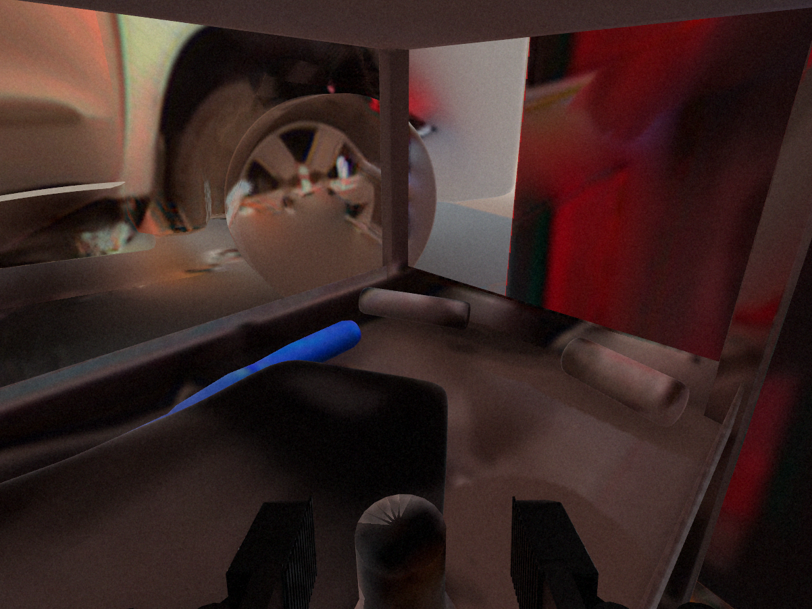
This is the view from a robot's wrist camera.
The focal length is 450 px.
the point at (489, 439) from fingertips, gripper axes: Right by 60 mm, down by 122 mm, forward by 246 mm.
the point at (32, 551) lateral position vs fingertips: Left by 133 mm.
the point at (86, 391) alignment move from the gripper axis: Left by 270 mm, down by 95 mm.
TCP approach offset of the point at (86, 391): 275 mm.
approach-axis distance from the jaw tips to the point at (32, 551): 62 mm.
